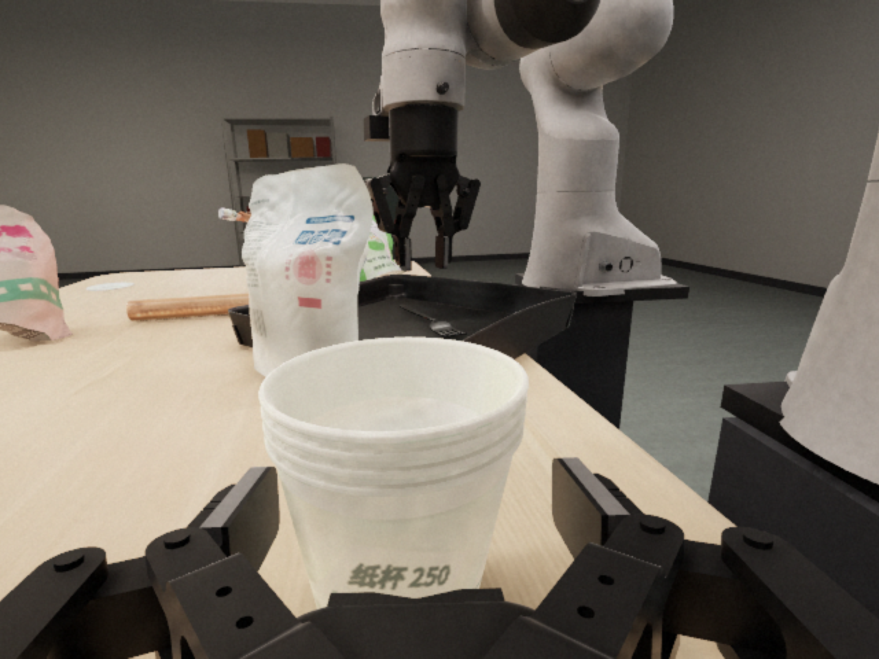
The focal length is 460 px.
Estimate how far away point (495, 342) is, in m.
0.385
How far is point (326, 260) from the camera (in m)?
0.313
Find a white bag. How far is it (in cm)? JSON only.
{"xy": [293, 294], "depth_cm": 32.8}
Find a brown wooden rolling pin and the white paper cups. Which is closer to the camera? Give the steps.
Brown wooden rolling pin: pixel (168, 309), depth: about 59.4 cm
White paper cups: pixel (447, 416), depth: about 17.0 cm
Depths: 17.0 < 59.4
Closer: white paper cups
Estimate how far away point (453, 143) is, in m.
0.489
